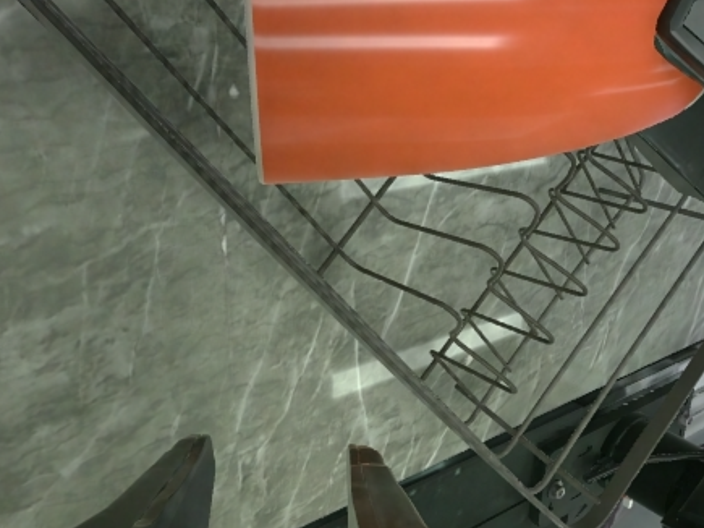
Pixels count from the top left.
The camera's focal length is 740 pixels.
Please tell me the depth of point <690, 47> as seen from the camera. I need it in millimeters. Answer in JSON.
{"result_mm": 149}
distance from camera to the black wire dish rack at <209, 182>? I need it in millimeters. Answer in JSON.
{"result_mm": 202}
How far does point <264, 274> lie from the point of view of this shot? I need it in millimeters. Answer in JSON.
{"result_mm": 366}
So how far away from us is point <463, 83> in this picture? I need it in millimeters. Answer in JSON.
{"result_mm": 148}
depth from camera for point <262, 122>
I need it in millimeters. Answer in JSON.
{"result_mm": 149}
Camera distance of point <214, 106>? I need it in millimeters. Answer in JSON.
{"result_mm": 325}
